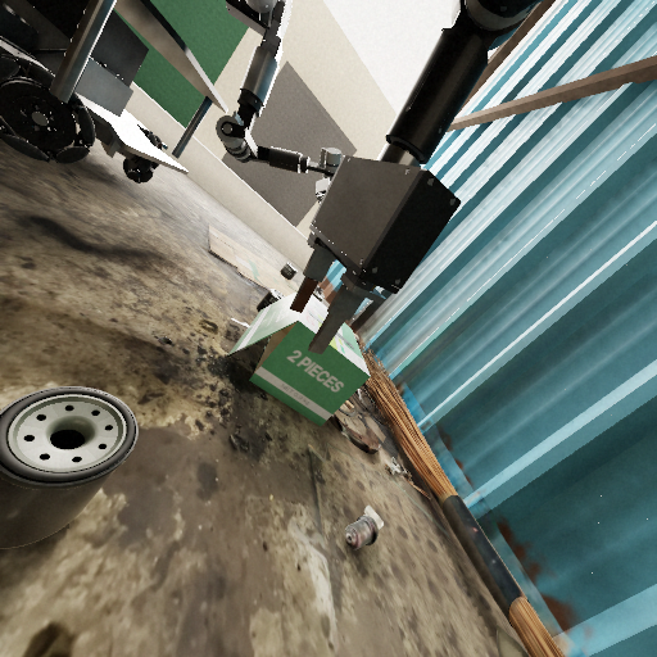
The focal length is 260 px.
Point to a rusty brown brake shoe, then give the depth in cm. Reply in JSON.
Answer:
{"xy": [372, 444], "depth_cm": 54.6}

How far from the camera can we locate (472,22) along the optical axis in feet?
0.611

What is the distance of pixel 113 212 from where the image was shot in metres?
0.543

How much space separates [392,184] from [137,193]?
83.1 centimetres

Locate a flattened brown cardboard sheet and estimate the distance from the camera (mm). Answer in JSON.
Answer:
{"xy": [238, 258], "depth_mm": 919}

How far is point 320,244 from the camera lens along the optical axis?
0.293 meters

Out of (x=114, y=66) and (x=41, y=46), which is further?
(x=114, y=66)

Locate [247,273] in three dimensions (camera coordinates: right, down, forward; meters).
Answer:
(-0.267, -0.179, 0.850)

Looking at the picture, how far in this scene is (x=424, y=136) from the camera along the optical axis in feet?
0.671

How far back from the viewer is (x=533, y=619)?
36.0 cm

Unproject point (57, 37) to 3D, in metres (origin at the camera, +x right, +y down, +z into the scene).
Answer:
(-0.468, -0.501, 0.447)

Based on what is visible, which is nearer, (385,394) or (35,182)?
(35,182)

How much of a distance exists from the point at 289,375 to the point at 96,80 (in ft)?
2.210

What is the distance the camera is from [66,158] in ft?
1.508

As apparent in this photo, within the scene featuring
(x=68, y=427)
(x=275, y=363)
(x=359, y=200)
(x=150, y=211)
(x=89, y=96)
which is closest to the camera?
(x=68, y=427)

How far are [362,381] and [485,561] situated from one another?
0.341 m

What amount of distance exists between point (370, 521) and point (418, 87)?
0.455 m

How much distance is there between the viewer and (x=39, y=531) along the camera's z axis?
15.0 cm

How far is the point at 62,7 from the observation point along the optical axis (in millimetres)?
434
